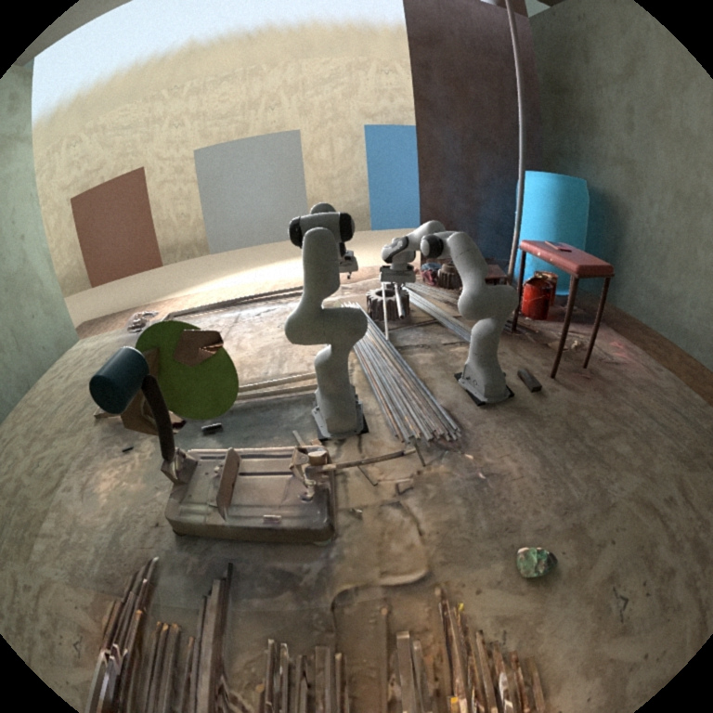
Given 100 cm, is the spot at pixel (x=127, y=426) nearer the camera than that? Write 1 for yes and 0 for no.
1
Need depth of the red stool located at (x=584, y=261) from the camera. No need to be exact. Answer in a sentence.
In this image, the depth of the red stool located at (x=584, y=261) is roughly 95 cm.
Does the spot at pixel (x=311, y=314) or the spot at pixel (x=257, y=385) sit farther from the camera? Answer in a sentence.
Of the spot at pixel (x=311, y=314) and the spot at pixel (x=257, y=385), the more distant from the viewpoint is the spot at pixel (x=257, y=385).
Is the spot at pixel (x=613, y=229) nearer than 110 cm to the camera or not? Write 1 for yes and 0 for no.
0
